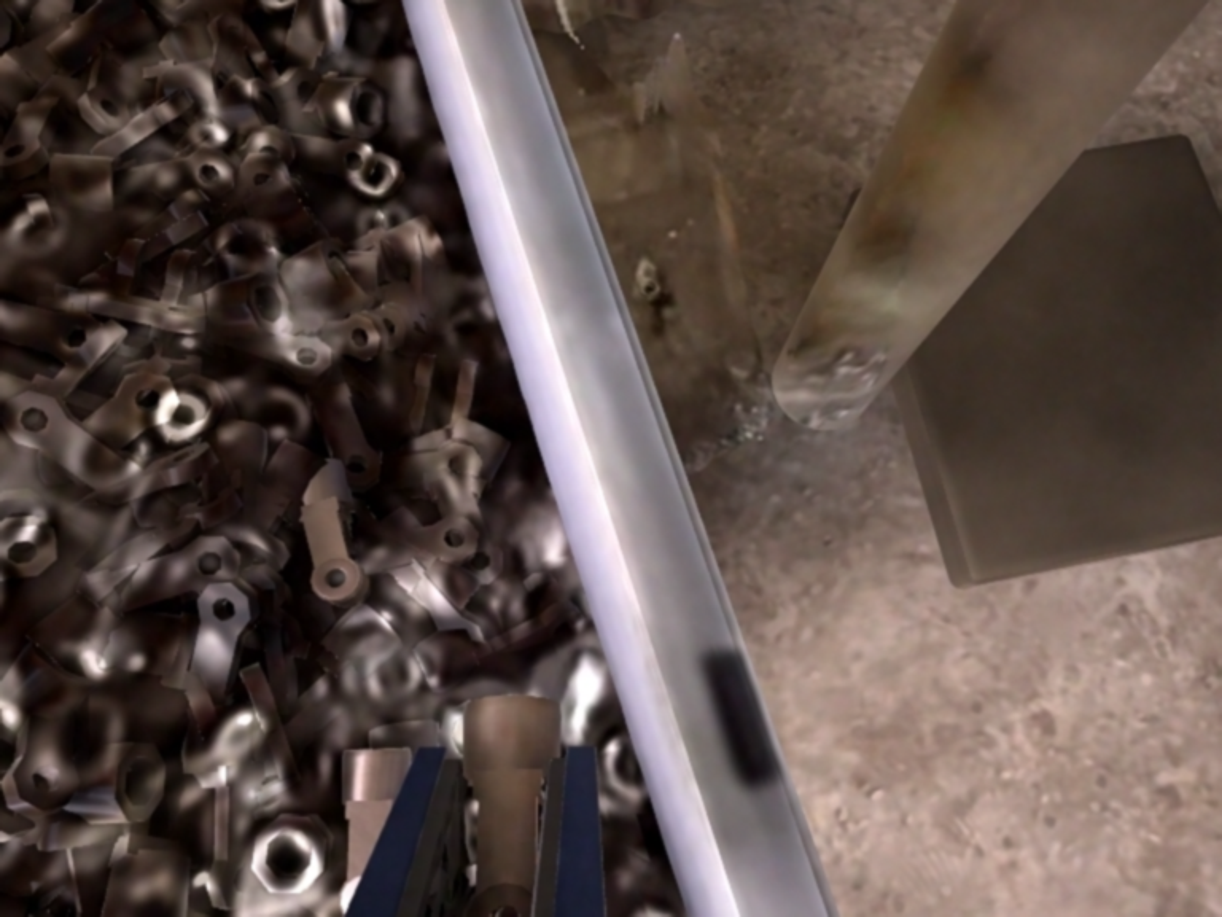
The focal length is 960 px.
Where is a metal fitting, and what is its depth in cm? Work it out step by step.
Pixel: (325, 508)
Edge pixels: (316, 474), (347, 607)
Size in pixels = √((347 − 316)² + (607 − 474)²) = 137 px
Actual size ≈ 3.1 cm
Distance = focal length × actual size ÷ size in pixels = 960 × 3.1 ÷ 137 = 21.7 cm
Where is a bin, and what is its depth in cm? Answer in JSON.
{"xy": [484, 66], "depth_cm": 17.5}
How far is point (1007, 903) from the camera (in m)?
0.745
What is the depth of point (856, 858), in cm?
75.2
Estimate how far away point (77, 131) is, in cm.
23.4
